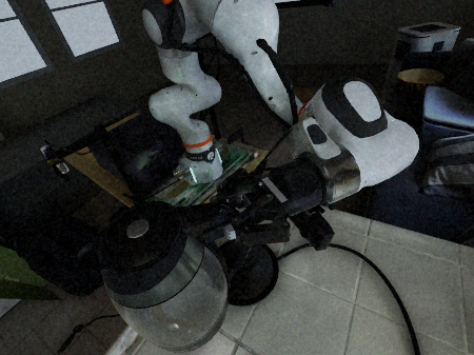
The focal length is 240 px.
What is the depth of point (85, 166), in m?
1.358
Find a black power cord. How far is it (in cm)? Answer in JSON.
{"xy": [367, 260], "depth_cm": 46.3}
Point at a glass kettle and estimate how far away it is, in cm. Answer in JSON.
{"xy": [160, 276], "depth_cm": 26.2}
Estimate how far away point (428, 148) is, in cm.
142.9
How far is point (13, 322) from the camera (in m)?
1.480
